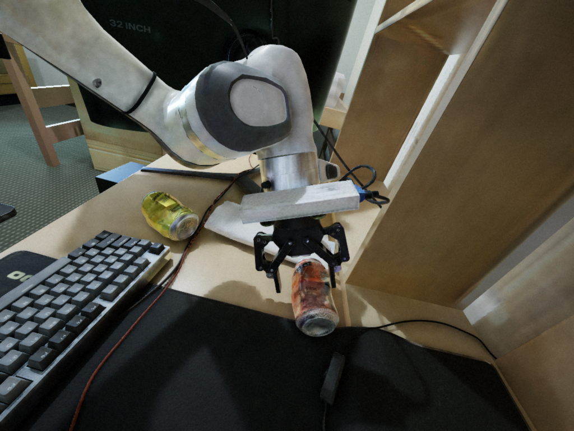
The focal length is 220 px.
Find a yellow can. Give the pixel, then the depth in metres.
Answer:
(174, 228), 0.422 metres

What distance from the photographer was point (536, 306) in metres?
0.356

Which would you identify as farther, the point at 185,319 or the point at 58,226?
the point at 58,226

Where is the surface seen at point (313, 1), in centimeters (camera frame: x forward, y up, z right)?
(55.0, 53.5, 6.5)

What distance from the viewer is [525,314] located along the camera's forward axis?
368mm

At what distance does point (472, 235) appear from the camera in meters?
0.341

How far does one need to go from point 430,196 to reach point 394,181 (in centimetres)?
65.5

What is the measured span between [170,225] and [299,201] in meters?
0.297

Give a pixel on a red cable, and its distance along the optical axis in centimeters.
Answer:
(130, 329), 30.0 centimeters

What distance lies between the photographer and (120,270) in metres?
0.338

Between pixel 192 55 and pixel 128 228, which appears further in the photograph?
pixel 192 55

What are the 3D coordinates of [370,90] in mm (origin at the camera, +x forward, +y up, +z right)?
(762, 433, 291)

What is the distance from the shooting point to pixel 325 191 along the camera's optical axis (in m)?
0.250

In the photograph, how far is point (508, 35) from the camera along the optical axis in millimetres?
213

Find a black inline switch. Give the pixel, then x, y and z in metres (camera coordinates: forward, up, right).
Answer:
(332, 385), at (0.277, -0.214, 0.058)

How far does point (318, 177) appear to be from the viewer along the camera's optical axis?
0.314m

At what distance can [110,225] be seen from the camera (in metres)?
0.449

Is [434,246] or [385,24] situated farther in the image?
[385,24]

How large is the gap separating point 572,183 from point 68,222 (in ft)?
2.677

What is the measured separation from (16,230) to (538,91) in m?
2.114

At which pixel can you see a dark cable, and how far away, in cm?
(143, 298), 33.7 cm
